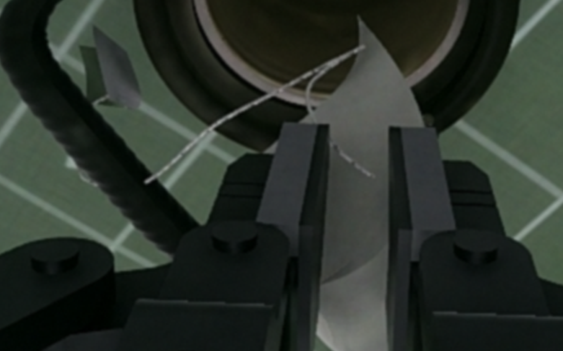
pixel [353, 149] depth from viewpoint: 158 mm.
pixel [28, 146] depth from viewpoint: 311 mm.
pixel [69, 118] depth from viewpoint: 182 mm.
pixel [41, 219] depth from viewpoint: 327 mm.
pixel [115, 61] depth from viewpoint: 235 mm.
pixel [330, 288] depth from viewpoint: 146 mm.
